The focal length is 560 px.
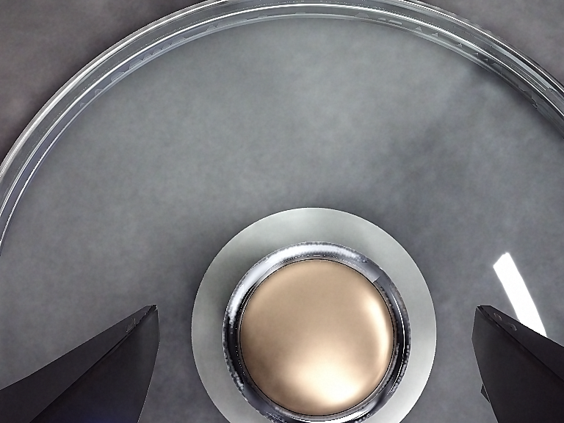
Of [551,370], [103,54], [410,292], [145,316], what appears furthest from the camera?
[103,54]

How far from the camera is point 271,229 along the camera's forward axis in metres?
0.163

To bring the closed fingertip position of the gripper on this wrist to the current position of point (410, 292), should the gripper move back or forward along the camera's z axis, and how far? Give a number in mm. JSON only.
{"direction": "forward", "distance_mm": 26}

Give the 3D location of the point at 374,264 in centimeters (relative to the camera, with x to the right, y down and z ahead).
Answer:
(2.2, 1.3, 13.6)

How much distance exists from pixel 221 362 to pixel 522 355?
0.083 m

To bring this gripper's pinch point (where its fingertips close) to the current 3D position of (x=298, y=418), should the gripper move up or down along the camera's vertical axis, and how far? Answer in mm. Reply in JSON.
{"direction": "down", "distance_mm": 20}

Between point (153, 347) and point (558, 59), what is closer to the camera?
point (153, 347)

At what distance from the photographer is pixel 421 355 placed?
0.158 m

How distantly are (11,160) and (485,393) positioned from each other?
164mm

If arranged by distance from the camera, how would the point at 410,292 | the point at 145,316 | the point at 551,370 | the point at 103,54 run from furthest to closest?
the point at 103,54 > the point at 410,292 > the point at 145,316 > the point at 551,370

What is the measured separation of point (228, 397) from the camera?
15.8 centimetres

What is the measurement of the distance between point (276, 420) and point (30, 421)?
0.063 metres

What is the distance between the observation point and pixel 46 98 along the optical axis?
0.681 ft

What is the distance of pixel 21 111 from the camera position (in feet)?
0.679

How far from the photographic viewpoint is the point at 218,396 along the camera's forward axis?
158mm

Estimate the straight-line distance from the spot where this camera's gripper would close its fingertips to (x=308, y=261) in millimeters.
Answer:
16

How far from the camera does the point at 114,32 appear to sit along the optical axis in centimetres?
21.0

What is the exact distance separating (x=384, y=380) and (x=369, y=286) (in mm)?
22

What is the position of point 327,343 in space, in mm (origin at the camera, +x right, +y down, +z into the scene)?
(10, 31, 131)

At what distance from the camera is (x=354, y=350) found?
13.1 cm

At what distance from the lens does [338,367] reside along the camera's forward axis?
0.130m

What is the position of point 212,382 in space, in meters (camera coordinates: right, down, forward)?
(-0.020, 0.048, 0.159)

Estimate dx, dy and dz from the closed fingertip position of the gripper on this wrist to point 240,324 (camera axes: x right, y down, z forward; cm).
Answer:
(-1.8, -0.1, 0.1)

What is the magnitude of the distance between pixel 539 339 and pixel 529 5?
0.475 feet

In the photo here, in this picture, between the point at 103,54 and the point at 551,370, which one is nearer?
the point at 551,370

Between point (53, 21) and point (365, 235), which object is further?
point (53, 21)
